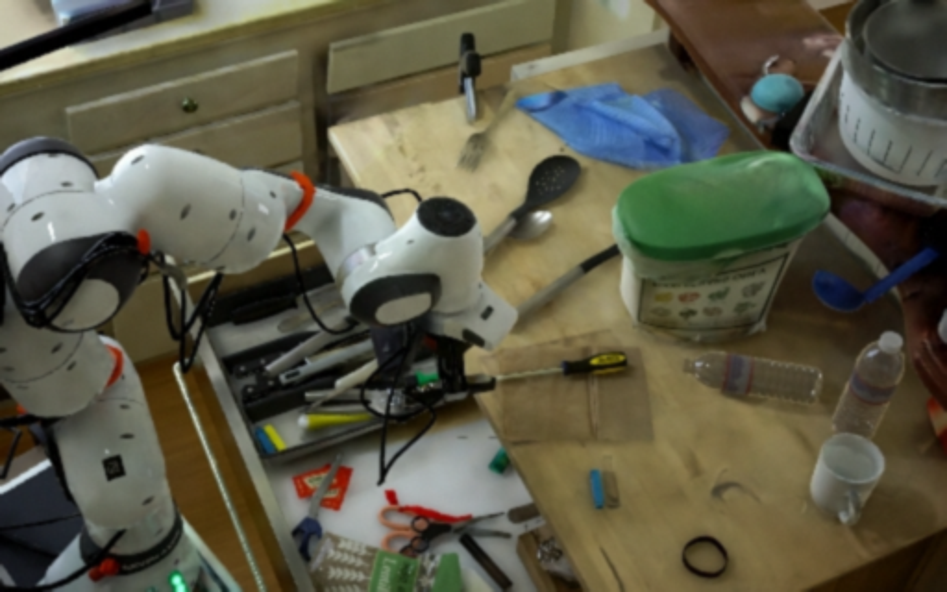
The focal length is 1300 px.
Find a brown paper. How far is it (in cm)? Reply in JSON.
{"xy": [565, 413], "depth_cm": 183.5}
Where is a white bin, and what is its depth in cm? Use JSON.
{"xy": [683, 217], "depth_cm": 178.1}
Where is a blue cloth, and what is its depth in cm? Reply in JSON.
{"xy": [670, 132], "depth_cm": 222.4}
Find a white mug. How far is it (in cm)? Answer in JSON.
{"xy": [842, 494], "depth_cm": 168.4}
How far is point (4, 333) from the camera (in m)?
1.284
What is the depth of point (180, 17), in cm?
239.5
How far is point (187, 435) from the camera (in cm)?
287.3
